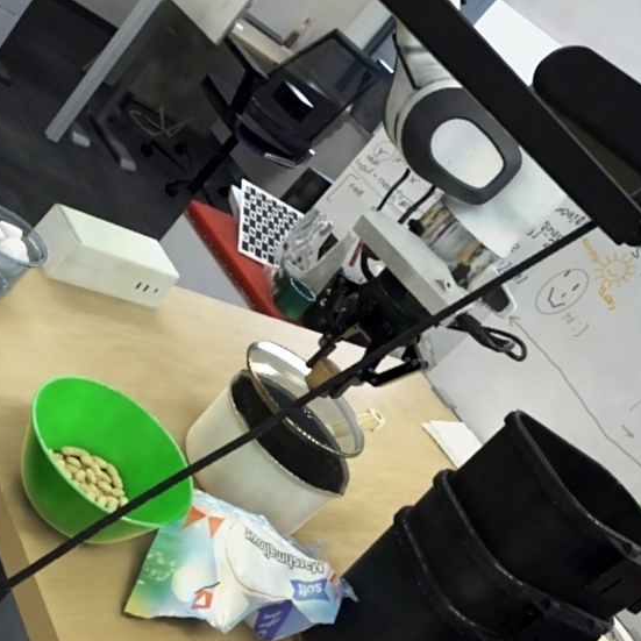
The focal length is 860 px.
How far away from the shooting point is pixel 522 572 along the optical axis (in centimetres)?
67.0

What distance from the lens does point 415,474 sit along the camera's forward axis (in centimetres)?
133.8

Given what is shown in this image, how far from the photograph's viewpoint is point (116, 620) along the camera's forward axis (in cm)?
65.0

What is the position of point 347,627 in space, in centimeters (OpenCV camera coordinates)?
(2.2, 26.5, 74.5)

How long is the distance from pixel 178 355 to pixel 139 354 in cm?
7.9

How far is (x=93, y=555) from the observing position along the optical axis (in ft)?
2.247

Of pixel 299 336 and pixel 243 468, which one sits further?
pixel 299 336

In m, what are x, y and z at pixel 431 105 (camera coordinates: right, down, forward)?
(0.097, -0.191, 0.768)

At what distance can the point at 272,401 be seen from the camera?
33.75 inches

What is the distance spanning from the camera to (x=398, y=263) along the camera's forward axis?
793 millimetres

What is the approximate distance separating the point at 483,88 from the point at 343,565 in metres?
0.748

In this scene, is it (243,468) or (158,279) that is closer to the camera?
(243,468)

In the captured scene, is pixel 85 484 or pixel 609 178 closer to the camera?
pixel 609 178

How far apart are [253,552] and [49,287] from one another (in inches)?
16.20

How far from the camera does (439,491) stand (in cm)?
72.6

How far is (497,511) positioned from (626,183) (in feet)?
1.208

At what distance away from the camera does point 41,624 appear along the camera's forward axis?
609 mm

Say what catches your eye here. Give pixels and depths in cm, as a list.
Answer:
- white box [109, 263]: 100.8 cm
